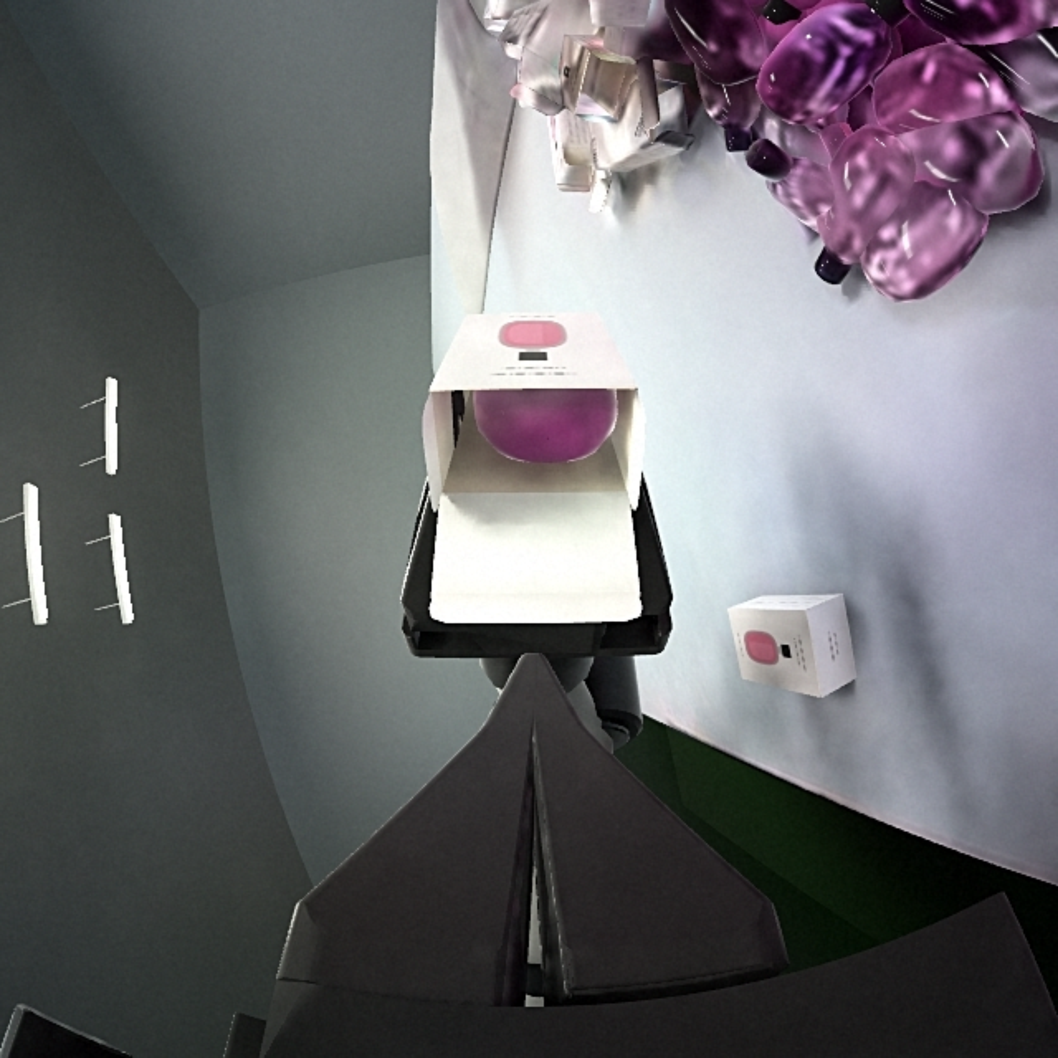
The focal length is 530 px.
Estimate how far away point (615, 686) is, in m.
0.264
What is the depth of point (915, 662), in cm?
19.5
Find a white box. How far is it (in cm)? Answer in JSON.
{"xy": [539, 521], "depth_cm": 12.6}
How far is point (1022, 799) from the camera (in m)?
0.130
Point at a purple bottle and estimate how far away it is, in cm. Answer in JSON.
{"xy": [847, 40], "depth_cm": 9.8}
